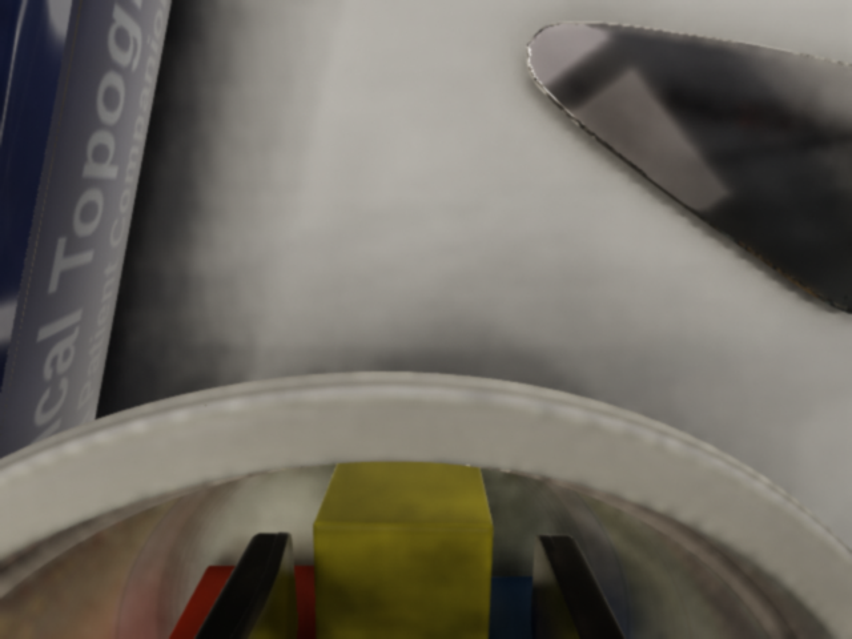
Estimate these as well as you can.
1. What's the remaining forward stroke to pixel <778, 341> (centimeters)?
3.1 centimeters ahead.
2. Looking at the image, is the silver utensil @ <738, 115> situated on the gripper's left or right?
right
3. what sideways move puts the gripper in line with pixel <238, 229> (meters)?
0.036 meters left.
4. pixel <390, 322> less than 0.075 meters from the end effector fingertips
Yes
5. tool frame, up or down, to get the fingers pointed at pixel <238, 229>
You'd move up.
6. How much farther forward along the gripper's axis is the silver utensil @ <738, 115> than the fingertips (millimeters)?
25 millimeters in the pointing direction.
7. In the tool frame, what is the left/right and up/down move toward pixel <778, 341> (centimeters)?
Go 8.3 centimeters right and 3.5 centimeters up.
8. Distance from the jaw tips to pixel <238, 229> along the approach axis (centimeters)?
Close to 2.3 centimeters.
